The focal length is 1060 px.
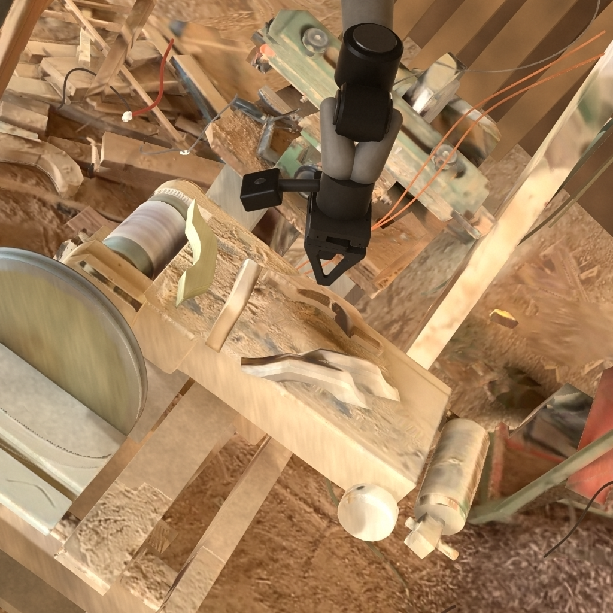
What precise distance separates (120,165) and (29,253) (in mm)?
1648

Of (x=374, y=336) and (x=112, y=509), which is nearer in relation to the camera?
(x=112, y=509)

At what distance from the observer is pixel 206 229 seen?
1340mm

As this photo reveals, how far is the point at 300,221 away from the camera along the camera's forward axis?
1997 mm

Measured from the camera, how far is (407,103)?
6.582 ft

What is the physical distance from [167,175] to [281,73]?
78.7cm

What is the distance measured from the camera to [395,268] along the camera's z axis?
205.8 cm

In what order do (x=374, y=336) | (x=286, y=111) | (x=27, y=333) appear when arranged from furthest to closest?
(x=286, y=111) → (x=374, y=336) → (x=27, y=333)

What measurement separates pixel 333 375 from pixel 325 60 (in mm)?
941

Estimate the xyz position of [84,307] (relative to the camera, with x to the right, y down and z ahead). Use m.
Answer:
(-0.225, 0.001, 1.073)

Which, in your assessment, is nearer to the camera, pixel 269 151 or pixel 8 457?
pixel 8 457

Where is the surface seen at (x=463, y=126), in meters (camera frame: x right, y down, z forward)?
(0.347, -0.399, 2.340)

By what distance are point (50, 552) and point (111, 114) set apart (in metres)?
1.91

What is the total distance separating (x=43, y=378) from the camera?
1135 millimetres

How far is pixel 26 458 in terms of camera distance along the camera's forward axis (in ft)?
3.50

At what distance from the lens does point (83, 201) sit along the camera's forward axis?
8.763 ft

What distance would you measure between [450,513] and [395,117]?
0.51 m

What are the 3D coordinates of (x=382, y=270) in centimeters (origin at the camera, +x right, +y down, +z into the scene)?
(14.3, -6.8, 198.7)

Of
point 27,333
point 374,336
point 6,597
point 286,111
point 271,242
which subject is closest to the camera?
point 27,333

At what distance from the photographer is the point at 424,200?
1996mm

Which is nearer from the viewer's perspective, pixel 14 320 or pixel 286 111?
pixel 14 320

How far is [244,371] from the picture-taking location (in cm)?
123.7

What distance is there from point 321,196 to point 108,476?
0.60 metres
